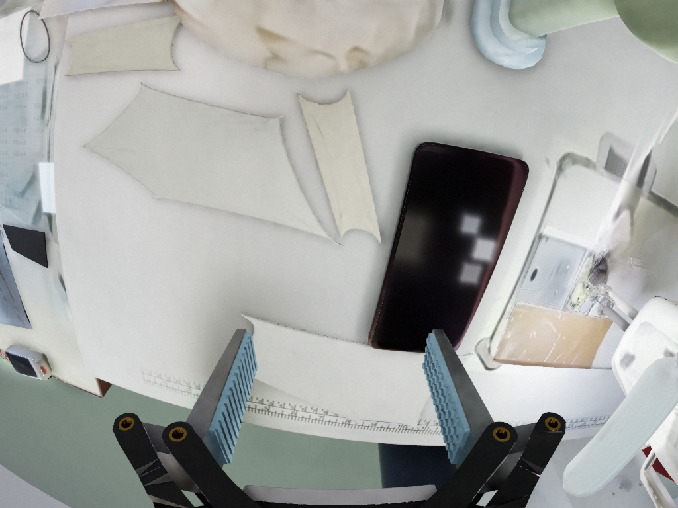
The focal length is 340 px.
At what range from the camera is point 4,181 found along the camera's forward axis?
217mm

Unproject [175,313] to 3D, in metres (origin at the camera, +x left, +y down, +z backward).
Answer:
(0.131, 0.048, -0.250)

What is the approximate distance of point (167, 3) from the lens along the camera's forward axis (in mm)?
161

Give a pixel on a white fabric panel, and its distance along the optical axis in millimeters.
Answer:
(193,139), 196 millimeters

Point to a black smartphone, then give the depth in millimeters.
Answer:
(435,266), 221 millimeters

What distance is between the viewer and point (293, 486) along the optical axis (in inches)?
64.09

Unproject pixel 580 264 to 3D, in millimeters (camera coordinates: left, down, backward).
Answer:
(-197, 9, -231)

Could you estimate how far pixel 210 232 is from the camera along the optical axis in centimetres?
22.3

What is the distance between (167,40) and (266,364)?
0.821 ft

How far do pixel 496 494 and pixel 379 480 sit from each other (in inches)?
76.35

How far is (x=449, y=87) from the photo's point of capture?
18.6 centimetres

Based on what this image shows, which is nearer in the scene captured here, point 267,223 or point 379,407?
point 267,223

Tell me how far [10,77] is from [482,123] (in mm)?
401

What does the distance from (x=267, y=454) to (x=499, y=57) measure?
5.926ft

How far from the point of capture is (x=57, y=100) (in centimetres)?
18.1

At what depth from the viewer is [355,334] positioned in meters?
0.255

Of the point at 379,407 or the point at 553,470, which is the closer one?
the point at 379,407

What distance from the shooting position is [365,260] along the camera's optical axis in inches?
9.09

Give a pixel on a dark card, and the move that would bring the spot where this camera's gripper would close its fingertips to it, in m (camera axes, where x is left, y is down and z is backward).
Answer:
(31, 239), offset (0.302, -0.057, -0.071)

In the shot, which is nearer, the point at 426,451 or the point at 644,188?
the point at 644,188
